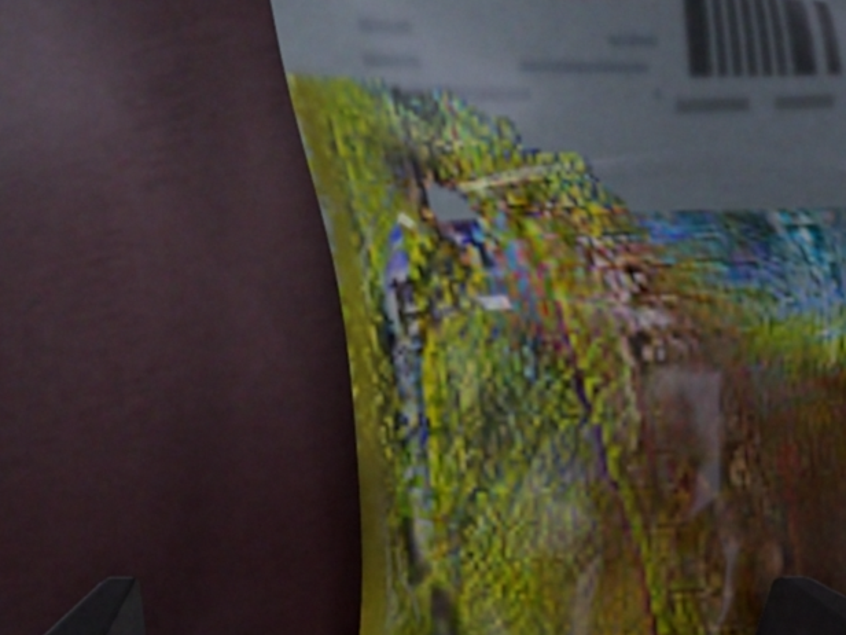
what's the forward distance to the point at (213, 107) from the fingertips along the gripper's pointing direction
Give it in cm. Reply in plain English. 4.6 cm from the fingertips.
Are the gripper fingertips closer than 10 cm to the point at (21, 516)? Return a boolean. True
Relative to the claw's center line in the wrist camera, how far up or down is the point at (213, 107)? Give it in cm. Reply in plain English. 3.9 cm up relative to the gripper axis.
Project the fingertip-to-point at (761, 73) vector onto the approach axis: how long is it? Give it in cm. Reply in plain English. Around 3.9 cm to go.
Operator question: how far should I jog the arm left/right and up/down to center on the point at (761, 73)? Give it in cm. Reply in plain English. Shift 3.6 cm to the right and 4.5 cm up.
How far left or right should I steer the arm to line up with the point at (213, 107)? Give it in cm. Reply in plain English. Around 2.6 cm to the left.
